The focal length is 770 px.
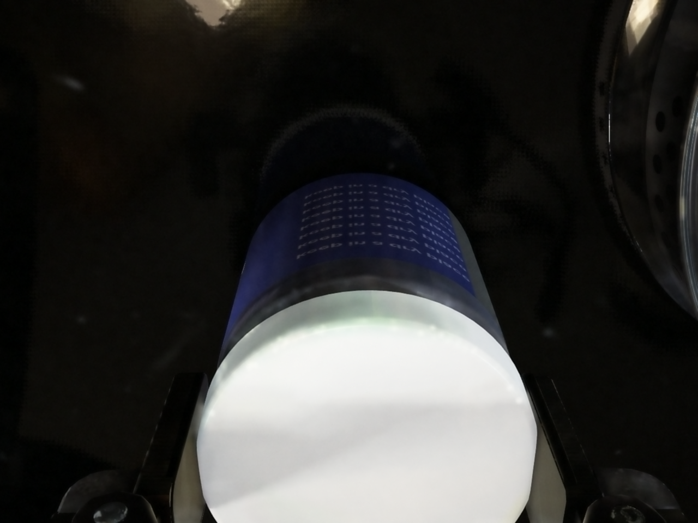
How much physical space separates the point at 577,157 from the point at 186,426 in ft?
0.44

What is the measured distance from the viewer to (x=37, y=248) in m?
0.22

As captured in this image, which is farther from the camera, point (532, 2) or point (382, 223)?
point (532, 2)

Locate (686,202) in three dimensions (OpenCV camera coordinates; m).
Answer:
(0.078, -0.014, 0.178)

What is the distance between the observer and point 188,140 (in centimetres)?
20.7

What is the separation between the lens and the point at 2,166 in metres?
0.21

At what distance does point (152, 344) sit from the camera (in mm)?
232

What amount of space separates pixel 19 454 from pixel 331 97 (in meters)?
0.15

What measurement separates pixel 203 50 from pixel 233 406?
102mm

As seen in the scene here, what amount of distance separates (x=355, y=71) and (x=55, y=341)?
120 mm

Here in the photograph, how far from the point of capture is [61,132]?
0.20 meters

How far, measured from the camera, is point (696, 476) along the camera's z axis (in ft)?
0.85

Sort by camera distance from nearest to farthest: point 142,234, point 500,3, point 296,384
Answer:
point 296,384
point 500,3
point 142,234

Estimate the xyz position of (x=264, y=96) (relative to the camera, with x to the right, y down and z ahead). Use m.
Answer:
(-0.022, -0.044, 0.203)

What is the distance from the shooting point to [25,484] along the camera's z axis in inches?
9.89

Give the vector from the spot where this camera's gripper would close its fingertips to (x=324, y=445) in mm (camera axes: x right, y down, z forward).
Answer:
(-8, 5, -24)

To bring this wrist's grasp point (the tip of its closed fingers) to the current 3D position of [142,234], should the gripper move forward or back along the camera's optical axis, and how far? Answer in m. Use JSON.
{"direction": "forward", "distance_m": 0.052}

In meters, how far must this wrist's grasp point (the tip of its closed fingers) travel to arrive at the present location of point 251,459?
0.03

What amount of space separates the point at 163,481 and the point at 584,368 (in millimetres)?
156

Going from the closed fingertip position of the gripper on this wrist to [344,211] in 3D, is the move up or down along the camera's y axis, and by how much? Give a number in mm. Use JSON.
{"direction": "up", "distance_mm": 41}

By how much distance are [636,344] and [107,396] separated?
0.543 feet

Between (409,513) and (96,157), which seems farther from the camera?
(96,157)

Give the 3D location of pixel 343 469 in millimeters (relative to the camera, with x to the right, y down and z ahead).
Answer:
(-1, 39, 144)

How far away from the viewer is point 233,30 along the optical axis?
196 mm

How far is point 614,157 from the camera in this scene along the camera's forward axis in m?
0.21

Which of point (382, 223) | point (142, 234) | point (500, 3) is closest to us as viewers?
point (382, 223)

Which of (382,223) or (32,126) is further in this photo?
(32,126)
